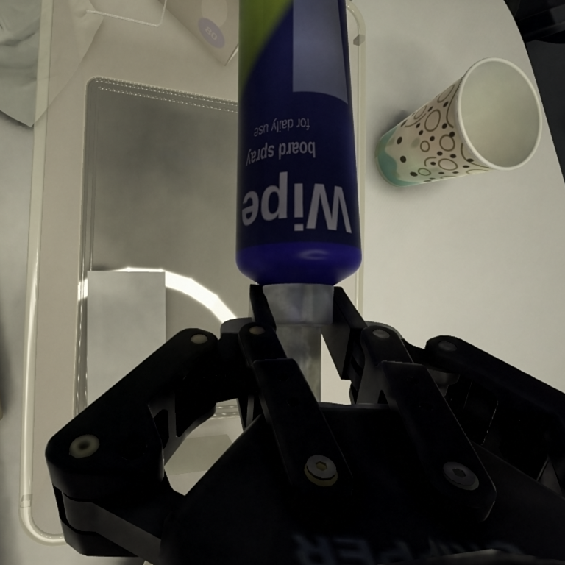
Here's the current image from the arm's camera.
planar gripper move to the paper cup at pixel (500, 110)	8.3in to the right, 3.0in up
fingertip approach offset of the paper cup	8.6in
